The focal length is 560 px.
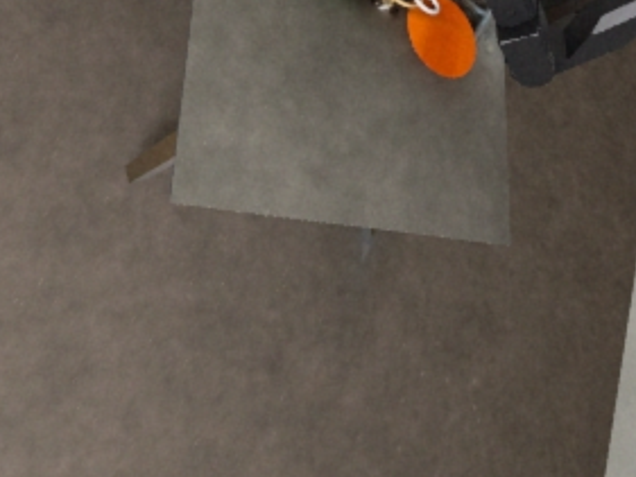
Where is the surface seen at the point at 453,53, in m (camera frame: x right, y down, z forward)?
(0.303, -0.416, 1.188)

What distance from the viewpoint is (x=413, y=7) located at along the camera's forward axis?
3.728 feet

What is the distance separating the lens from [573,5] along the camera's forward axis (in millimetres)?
1241

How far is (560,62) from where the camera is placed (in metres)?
1.082

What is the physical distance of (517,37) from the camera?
101.3 cm

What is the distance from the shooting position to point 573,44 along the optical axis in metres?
1.058

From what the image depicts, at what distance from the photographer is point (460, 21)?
1209mm

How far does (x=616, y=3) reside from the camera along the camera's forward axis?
95.4cm

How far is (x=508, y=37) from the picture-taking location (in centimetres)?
102.4

